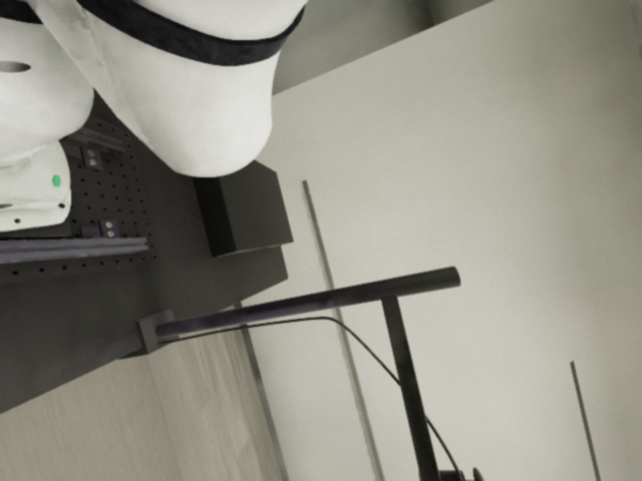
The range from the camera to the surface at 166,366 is 1242 millimeters.
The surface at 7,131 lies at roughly 173 millimeters from the camera.
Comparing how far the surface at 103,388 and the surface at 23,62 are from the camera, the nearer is the surface at 23,62.
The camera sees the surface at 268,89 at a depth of 161 millimeters.
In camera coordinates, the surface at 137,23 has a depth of 90 millimeters.
